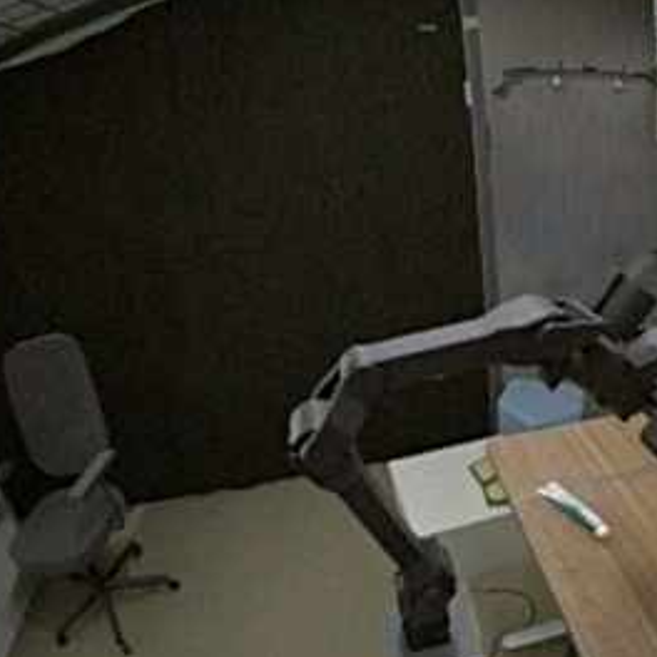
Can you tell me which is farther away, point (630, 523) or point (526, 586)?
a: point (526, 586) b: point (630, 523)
a: point (526, 586)
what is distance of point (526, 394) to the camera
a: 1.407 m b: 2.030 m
b: 2.030 m
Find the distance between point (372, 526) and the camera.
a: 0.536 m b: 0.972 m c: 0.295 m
a: 0.536 m
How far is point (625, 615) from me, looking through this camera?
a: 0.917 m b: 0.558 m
b: 0.558 m
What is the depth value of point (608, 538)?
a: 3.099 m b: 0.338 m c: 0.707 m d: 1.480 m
c: 0.707 m
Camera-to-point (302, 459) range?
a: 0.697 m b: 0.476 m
b: 0.476 m
